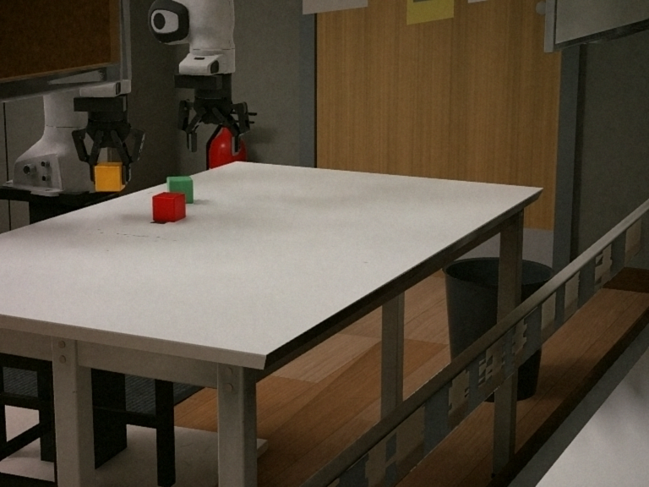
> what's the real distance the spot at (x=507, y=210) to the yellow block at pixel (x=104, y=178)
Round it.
roughly 0.8 m
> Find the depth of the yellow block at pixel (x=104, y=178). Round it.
roughly 2.5 m
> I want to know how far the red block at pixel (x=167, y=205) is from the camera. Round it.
roughly 2.5 m
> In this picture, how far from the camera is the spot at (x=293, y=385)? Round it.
roughly 3.6 m
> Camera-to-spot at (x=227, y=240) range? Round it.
roughly 2.4 m
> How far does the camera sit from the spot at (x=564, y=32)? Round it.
roughly 2.9 m
